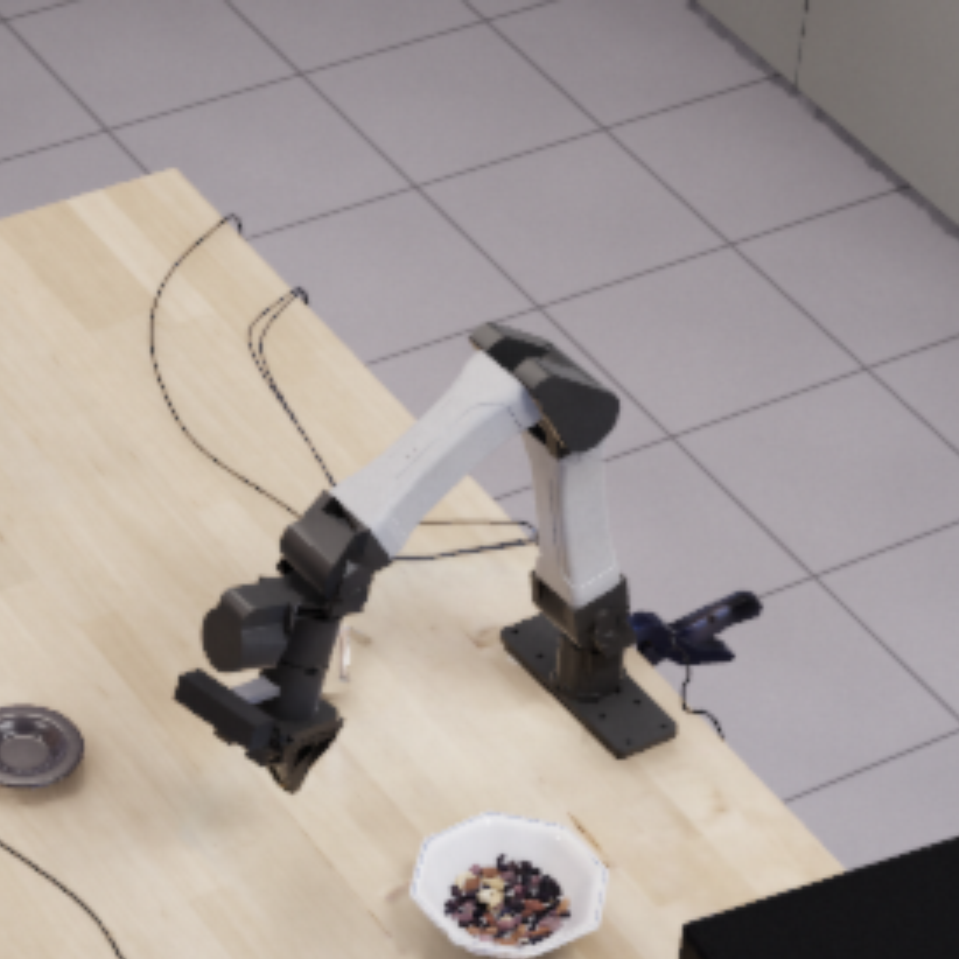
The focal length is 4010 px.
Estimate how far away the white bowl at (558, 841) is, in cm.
350.1
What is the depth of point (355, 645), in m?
3.79
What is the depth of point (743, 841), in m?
3.62
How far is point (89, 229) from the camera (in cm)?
425.7
